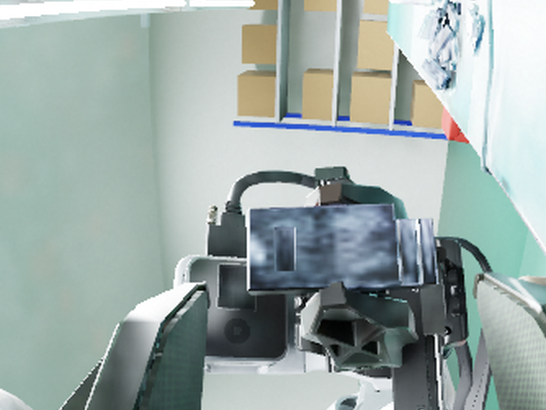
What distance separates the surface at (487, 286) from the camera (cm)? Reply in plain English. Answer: Depth: 9.6 cm.
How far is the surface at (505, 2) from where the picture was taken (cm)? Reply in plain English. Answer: Estimated at 40.1 cm.
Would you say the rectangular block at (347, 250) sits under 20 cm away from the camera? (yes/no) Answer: yes
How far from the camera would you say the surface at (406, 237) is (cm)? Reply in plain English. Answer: That's 11.7 cm.
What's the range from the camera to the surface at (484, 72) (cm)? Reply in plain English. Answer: Around 47.9 cm.
